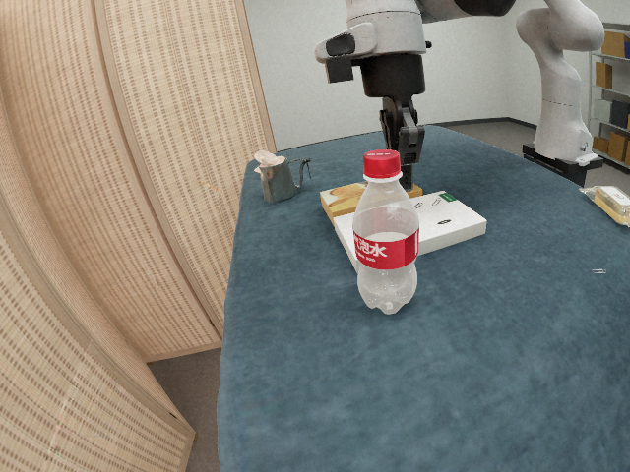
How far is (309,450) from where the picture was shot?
0.549 feet

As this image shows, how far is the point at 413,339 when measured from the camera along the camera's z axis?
9.38 inches

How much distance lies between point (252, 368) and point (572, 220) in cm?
51.0

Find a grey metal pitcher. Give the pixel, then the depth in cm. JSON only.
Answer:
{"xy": [275, 184], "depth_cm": 53.9}

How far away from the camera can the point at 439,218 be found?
36.2cm

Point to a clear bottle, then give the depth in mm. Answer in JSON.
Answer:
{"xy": [390, 222], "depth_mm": 210}

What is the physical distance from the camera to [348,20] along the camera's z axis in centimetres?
24.6

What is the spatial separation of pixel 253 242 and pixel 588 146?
0.85 meters

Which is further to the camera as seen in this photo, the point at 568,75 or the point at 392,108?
the point at 568,75

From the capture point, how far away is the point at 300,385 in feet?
0.72

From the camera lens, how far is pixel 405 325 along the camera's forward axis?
10.01 inches

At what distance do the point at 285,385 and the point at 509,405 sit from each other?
0.627 feet

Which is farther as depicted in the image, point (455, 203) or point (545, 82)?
point (545, 82)

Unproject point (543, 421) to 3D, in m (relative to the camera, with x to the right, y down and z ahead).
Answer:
(0.178, 0.145, 0.132)

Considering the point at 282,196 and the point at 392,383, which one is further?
the point at 282,196

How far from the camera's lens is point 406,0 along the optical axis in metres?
0.21

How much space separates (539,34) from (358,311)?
74.0 cm

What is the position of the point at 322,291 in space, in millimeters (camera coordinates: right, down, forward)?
(8, 64, 319)

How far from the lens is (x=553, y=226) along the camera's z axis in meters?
0.32

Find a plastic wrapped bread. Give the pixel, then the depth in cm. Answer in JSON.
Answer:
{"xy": [599, 195], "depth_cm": 32.3}
